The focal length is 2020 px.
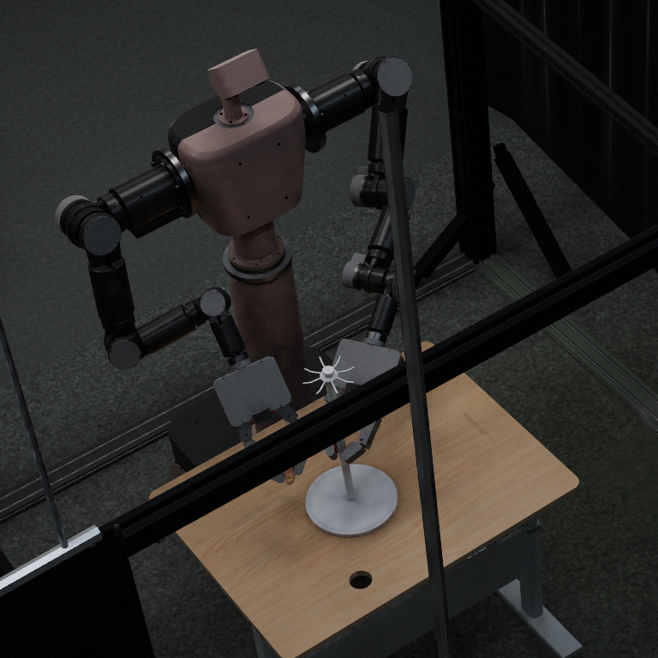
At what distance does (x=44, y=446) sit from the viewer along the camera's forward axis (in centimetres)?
561.3

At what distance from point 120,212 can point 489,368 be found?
5.188ft

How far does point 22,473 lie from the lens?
18.205ft

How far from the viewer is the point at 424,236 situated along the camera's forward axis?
6.083 metres

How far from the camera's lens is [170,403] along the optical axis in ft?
18.653

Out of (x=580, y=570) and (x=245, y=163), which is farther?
(x=580, y=570)

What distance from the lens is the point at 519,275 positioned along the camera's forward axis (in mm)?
5885

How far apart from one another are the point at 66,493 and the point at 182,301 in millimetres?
782

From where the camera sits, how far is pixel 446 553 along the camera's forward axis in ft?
14.450

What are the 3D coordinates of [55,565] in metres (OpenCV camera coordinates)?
(-0.346, 0.299, 2.556)

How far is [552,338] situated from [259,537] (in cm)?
150.9

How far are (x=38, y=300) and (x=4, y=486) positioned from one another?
0.742 m

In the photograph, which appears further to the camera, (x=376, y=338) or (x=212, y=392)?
(x=212, y=392)

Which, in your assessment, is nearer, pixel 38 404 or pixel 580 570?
pixel 580 570

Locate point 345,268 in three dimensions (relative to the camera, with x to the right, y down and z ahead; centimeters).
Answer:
(3.7, -13.5, 451.6)

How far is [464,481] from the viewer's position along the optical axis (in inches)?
179.09

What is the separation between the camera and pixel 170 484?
463.4cm
